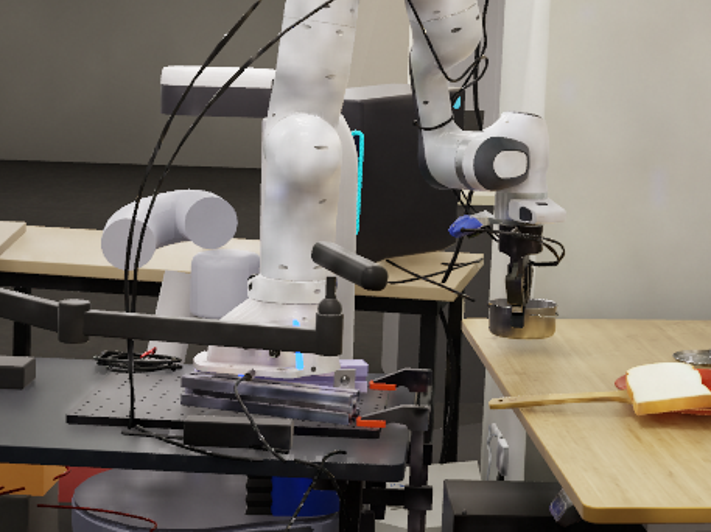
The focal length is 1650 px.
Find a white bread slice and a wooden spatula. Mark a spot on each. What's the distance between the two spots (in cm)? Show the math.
White bread slice: at (691, 391), depth ≈ 227.2 cm
Wooden spatula: at (571, 399), depth ≈ 234.1 cm
Offset across the image ≈ 15.9 cm
Depth offset = 234.1 - 227.2 = 6.9 cm
Total distance = sqrt(offset across the image^2 + depth offset^2) = sqrt(15.9^2 + 6.9^2) = 17.3 cm
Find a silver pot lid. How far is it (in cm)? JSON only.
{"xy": [700, 360], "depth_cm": 270.3}
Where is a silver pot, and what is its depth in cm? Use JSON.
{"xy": [500, 319], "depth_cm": 278.2}
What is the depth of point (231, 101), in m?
3.208
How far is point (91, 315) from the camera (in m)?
2.044
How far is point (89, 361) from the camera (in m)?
2.844
